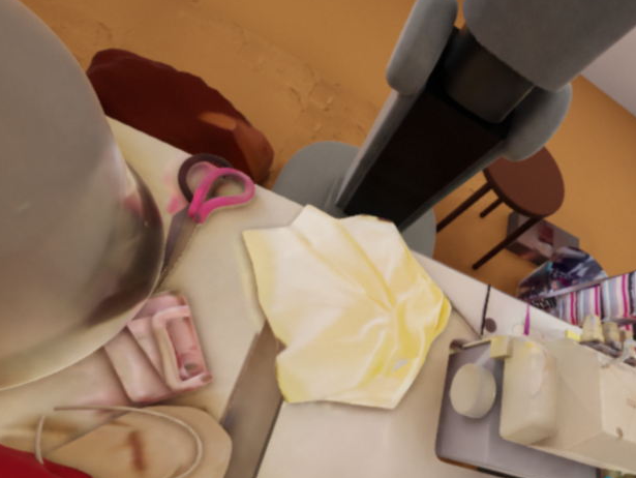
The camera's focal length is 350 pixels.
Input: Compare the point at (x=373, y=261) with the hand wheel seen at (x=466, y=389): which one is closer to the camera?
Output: the hand wheel seen at (x=466, y=389)
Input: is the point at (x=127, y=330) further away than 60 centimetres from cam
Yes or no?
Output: no
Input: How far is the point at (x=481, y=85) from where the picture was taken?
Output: 48.9 centimetres
